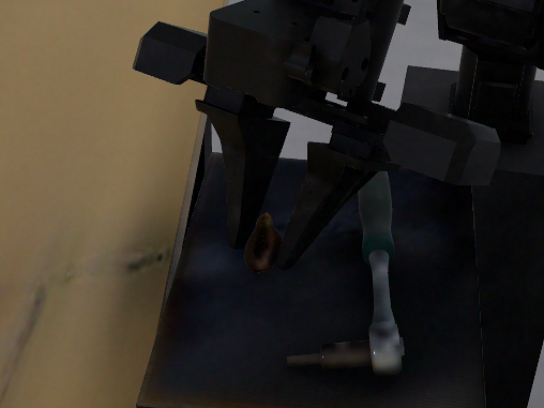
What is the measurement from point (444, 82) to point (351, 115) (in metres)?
0.378

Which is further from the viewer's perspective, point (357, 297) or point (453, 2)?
point (453, 2)

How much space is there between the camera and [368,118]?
1.615 feet

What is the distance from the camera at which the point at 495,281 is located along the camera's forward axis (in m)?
0.812

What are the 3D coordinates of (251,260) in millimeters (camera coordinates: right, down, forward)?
(-11, 29, 533)

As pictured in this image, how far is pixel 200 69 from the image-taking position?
21.41 inches

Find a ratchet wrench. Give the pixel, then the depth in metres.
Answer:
[382, 349], 0.467 metres

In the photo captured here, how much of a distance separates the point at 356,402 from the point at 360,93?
0.147 metres

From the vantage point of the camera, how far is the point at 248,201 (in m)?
0.534

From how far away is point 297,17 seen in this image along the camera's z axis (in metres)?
0.462

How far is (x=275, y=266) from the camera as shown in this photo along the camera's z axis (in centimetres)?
54.6

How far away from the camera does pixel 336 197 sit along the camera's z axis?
52.4 cm

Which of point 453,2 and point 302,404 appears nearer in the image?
point 302,404

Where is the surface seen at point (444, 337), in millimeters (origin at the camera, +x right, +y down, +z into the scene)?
(85, 66, 506)

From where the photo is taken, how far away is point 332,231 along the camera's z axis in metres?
0.571

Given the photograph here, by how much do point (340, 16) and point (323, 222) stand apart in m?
0.121

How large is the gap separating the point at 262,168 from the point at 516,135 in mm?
301

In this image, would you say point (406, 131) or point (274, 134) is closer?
point (406, 131)
